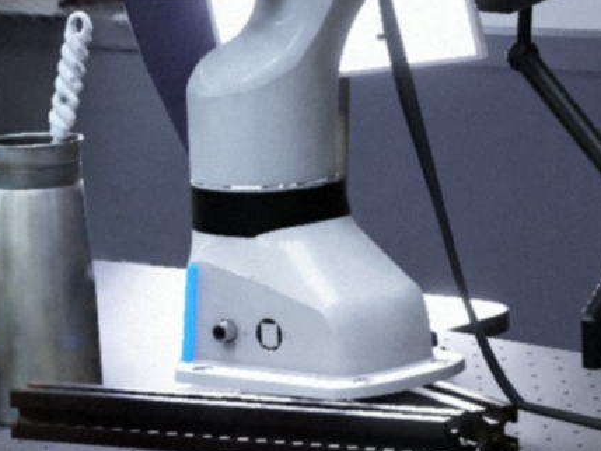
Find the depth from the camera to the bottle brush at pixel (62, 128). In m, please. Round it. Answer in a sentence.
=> The bottle brush at pixel (62, 128) has a depth from the camera of 2.8 meters.
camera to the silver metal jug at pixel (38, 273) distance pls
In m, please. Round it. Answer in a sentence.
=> The silver metal jug at pixel (38, 273) has a depth from the camera of 2.8 meters.
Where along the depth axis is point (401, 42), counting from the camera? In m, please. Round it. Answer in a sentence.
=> Point (401, 42) lies at roughly 2.5 meters from the camera.
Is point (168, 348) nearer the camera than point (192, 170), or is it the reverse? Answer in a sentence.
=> Of point (168, 348) and point (192, 170), the camera is closer to point (192, 170).
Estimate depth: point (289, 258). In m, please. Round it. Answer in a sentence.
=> Point (289, 258) lies at roughly 2.5 meters from the camera.
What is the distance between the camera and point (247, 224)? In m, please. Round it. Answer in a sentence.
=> Relative to the camera, point (247, 224) sits at a depth of 2.5 meters.
